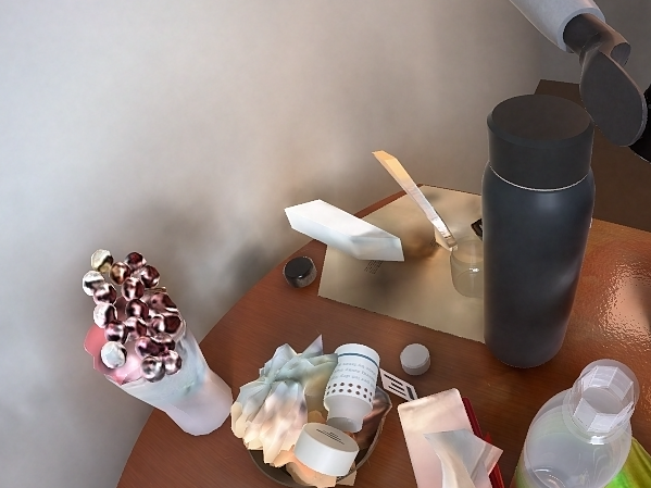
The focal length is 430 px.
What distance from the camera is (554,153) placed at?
255 millimetres

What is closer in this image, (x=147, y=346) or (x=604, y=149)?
(x=147, y=346)

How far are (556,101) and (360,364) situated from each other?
297 millimetres

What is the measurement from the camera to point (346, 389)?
1.246ft

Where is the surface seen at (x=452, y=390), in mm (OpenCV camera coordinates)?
(113, 131, 353)

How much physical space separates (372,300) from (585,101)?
1.206 feet

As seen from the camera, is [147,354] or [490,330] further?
[490,330]

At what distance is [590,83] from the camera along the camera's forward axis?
356 millimetres

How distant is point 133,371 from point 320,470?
0.645 feet

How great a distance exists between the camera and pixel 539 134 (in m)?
0.26

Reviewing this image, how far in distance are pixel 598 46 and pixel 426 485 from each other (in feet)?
1.51

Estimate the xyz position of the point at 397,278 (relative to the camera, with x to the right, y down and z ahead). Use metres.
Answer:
(0.100, 0.048, 0.588)

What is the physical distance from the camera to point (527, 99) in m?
0.30

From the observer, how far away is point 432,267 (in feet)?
1.92

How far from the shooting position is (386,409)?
40.6cm

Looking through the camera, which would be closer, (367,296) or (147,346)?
(147,346)

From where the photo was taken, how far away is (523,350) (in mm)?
403

